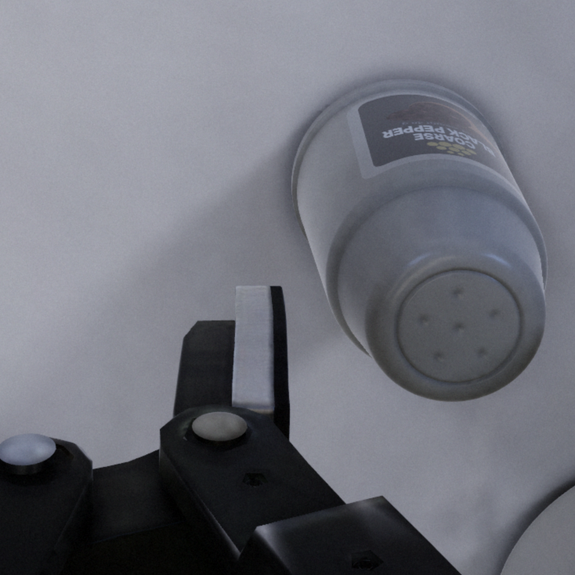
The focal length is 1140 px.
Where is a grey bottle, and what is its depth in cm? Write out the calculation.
Location: (435, 218)
Edge pixels: (323, 286), (523, 196)
Span in pixels = √((523 - 323)² + (286 - 196)²) = 219 px
Real span ≈ 3.6 cm
Depth = focal length × real span / span in pixels = 1140 × 3.6 / 219 = 18.7 cm
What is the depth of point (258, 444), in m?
0.11
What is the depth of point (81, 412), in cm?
26.0
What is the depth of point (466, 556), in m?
0.27
